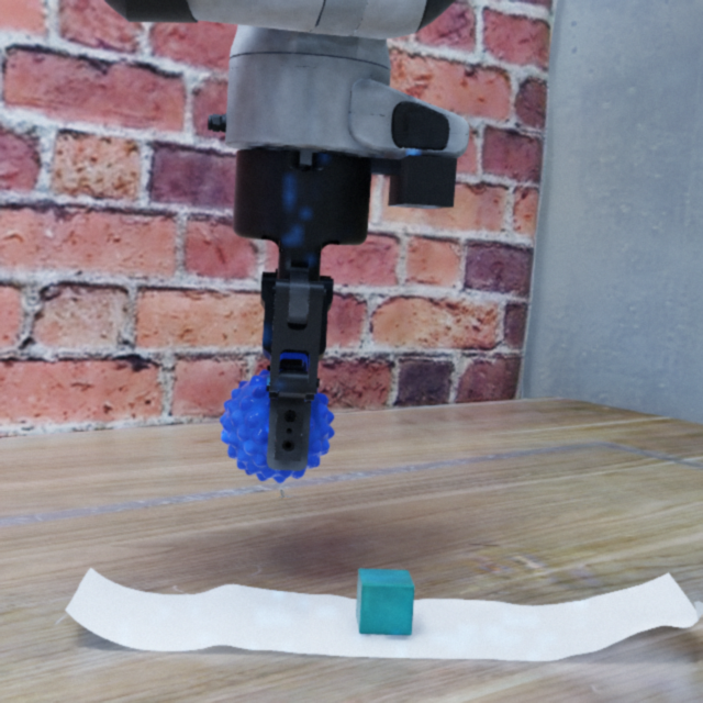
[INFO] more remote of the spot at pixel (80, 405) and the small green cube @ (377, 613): the spot at pixel (80, 405)
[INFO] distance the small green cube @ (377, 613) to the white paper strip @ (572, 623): 10.8 cm
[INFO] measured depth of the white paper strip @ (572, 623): 57.4 cm
